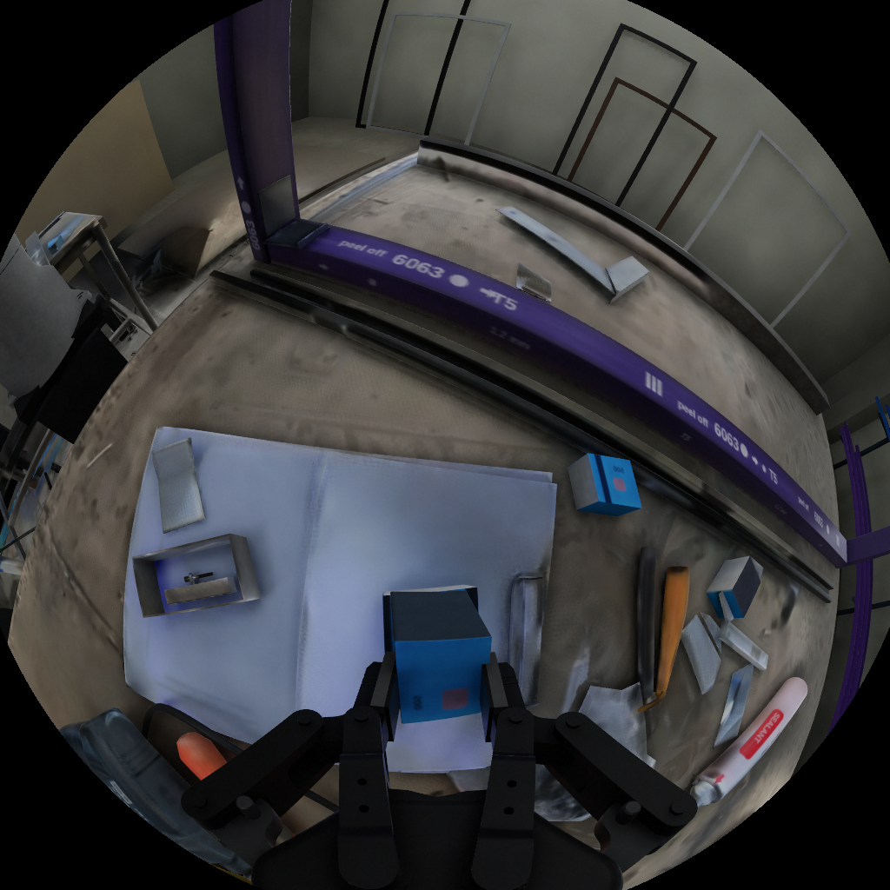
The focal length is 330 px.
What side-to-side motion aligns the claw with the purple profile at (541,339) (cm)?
Right by 8.3 centimetres.

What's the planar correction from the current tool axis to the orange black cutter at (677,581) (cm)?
Right by 19.7 centimetres, then down by 1.9 centimetres.

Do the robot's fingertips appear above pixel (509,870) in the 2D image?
Yes.

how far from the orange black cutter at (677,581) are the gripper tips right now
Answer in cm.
Around 22.0 centimetres.

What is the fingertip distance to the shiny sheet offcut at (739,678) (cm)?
Around 37.7 centimetres.

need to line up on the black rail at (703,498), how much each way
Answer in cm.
Right by 26.7 centimetres, then up by 4.0 centimetres.

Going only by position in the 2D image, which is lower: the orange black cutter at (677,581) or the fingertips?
The fingertips.

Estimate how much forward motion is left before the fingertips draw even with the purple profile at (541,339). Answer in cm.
Around 14.8 centimetres.

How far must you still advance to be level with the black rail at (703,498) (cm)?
Around 14.7 centimetres.

